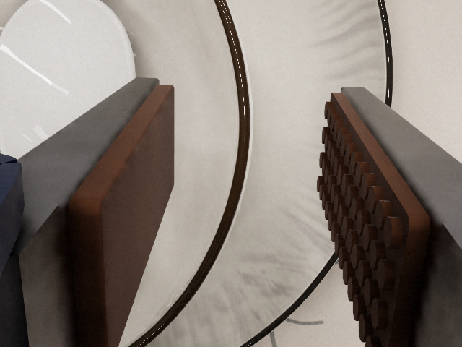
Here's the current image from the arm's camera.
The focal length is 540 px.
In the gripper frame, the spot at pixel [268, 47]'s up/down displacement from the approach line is 0.7 centimeters up.
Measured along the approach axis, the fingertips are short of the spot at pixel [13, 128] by 4.2 centimeters.
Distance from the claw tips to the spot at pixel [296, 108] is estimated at 6.5 centimeters.
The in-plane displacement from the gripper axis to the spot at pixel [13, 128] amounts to 6.4 centimeters to the left and 1.0 centimeters down.
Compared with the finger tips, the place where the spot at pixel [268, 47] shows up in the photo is higher.
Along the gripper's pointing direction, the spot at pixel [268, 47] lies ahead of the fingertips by 7.2 centimeters.
